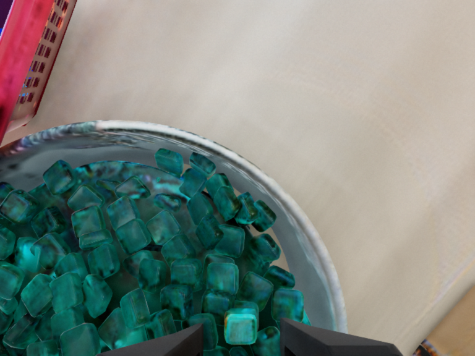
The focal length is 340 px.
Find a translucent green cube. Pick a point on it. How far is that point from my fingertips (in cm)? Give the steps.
Where the fingertips would meet: pixel (241, 334), depth ≈ 16.0 cm
Translucent green cube: pixel (234, 328), depth ≈ 16.1 cm
Ahead = object depth − fingertip depth = 16.1 − 16.0 = 0.1 cm
Right of the fingertips ≈ -0.3 cm
Down from the fingertips ≈ -0.2 cm
Straight-line distance = √(ahead² + right² + down²) = √(0.1² + (-0.3)² + (-0.2)²) = 0.4 cm
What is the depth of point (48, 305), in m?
0.167
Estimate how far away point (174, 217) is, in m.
0.194
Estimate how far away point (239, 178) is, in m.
0.210
